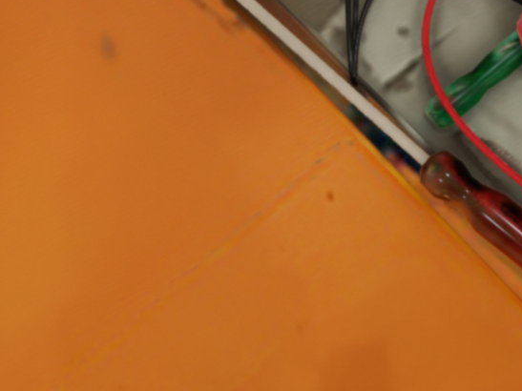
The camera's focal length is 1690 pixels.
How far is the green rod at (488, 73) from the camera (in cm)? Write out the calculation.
True span: about 1.4 cm
Endpoints: (479, 62), (497, 83)
Span in the image = sqrt((497 - 479)^2 + (83 - 62)^2) = 28 px
Depth = focal length * true span / span in the image = 1690 * 1.4 / 28 = 84.5 cm
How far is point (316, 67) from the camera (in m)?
0.873
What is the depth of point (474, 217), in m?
0.851
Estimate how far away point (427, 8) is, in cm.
87.2
